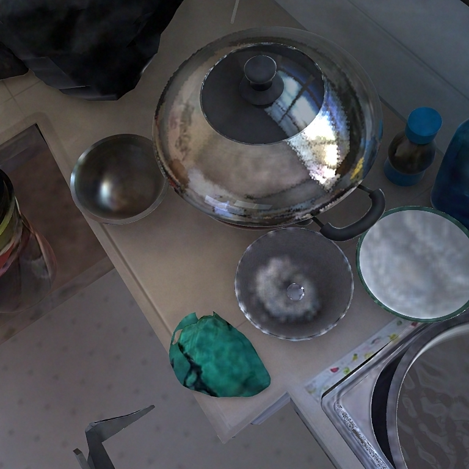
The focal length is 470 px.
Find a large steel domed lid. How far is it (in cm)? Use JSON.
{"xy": [275, 115], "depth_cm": 61.7}
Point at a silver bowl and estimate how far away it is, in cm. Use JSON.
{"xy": [316, 295], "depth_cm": 77.6}
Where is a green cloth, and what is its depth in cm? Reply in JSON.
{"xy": [203, 356], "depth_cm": 73.7}
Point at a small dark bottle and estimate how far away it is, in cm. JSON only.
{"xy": [399, 171], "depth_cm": 80.1}
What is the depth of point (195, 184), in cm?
63.8
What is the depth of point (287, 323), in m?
0.76
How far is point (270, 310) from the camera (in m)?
0.77
